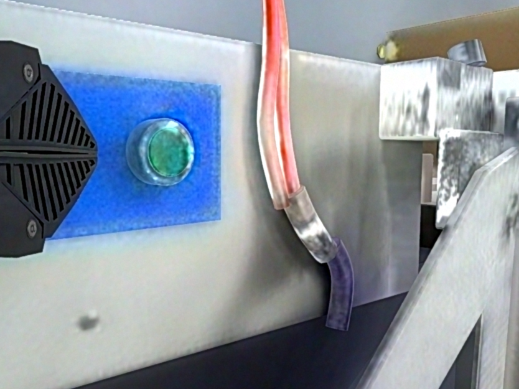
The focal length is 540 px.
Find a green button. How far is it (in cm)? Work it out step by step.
Pixel: (168, 152)
Endpoints: (168, 127), (168, 176)
Size in pixels = 176 - 127 = 49 px
Physical size ≈ 2.2 cm
Depth = focal length × physical size / size in pixels = 540 × 2.2 / 49 = 24.2 cm
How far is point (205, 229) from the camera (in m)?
0.278
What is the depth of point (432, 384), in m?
0.312
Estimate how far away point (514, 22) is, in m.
1.268
